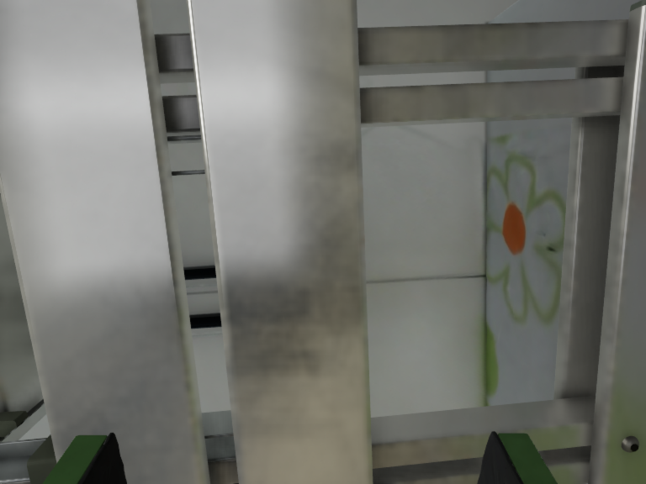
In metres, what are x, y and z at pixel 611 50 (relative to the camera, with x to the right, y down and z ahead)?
(0.111, -0.073, 0.153)

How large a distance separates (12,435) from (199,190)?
29.0 cm

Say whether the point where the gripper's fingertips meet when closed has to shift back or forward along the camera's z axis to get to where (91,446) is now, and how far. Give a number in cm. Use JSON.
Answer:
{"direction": "back", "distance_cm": 2.1}

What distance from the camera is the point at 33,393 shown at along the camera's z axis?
1.017ft

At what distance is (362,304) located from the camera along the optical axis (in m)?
0.150

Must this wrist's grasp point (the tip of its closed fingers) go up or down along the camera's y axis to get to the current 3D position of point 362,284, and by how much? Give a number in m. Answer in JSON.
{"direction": "up", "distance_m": 0.035}

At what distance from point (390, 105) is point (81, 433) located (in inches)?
6.69

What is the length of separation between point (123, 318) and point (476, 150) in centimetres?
44.2

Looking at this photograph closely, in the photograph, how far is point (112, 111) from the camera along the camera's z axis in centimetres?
13.0

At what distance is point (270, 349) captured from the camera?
15.0 cm

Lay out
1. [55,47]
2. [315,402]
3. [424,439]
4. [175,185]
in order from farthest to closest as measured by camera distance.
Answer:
[175,185]
[424,439]
[315,402]
[55,47]

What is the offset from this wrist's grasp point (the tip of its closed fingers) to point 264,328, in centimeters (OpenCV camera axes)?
(-1.7, -1.8, 3.8)

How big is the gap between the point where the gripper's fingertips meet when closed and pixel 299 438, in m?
0.056

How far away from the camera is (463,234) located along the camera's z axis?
49.4cm

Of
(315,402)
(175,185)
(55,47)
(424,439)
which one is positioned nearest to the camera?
(55,47)

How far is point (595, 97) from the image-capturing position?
15.5cm

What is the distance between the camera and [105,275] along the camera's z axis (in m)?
0.140

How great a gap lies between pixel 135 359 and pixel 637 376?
0.676 ft

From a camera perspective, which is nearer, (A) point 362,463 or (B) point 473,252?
(A) point 362,463

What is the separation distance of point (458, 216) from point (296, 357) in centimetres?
38.9

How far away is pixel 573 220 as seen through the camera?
0.187 metres

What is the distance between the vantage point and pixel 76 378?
0.146 m

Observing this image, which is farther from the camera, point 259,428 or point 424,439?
point 424,439

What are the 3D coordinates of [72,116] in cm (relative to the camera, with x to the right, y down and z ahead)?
(-8.1, -4.1, 12.9)

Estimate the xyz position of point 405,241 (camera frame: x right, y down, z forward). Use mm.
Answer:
(101, -1, 493)

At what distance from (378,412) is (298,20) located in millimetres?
508

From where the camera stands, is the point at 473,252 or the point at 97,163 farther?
the point at 473,252
